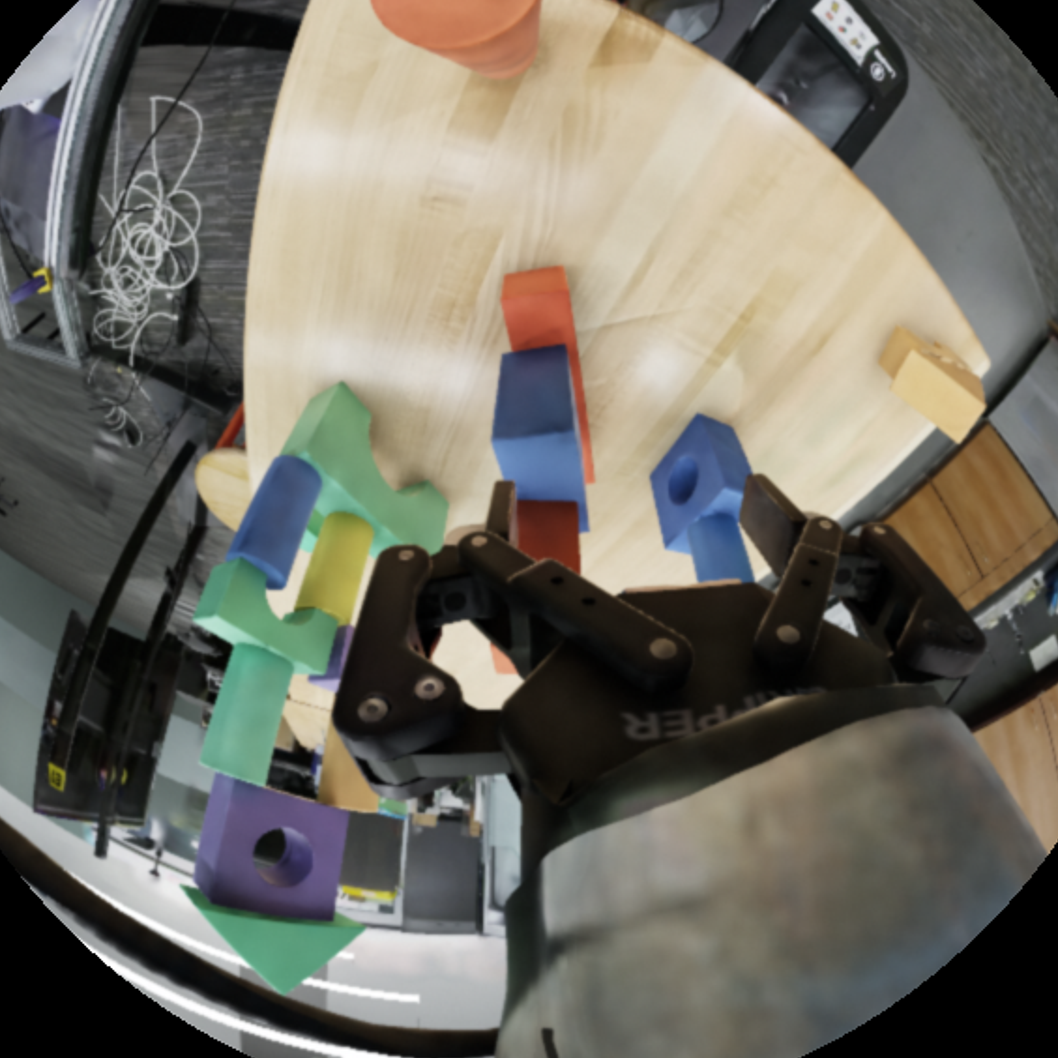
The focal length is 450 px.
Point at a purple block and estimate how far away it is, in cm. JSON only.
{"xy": [304, 873], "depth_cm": 15.3}
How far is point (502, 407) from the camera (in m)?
0.209
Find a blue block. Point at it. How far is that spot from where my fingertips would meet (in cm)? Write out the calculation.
Where the fingertips would meet: pixel (627, 483), depth: about 16.9 cm
Blue block: pixel (527, 440), depth: about 19.2 cm
Ahead = object depth - fingertip depth = 19.2 - 16.9 = 2.3 cm
Right of the fingertips: about -3.9 cm
Down from the fingertips: about -1.8 cm
Total distance = sqrt(ahead^2 + right^2 + down^2) = sqrt(2.3^2 + (-3.9)^2 + (-1.8)^2) = 4.9 cm
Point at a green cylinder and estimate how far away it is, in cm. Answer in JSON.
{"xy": [255, 736], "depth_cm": 16.9}
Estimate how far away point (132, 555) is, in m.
1.068
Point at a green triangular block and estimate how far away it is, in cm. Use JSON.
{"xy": [336, 933], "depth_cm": 13.4}
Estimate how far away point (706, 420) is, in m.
0.313
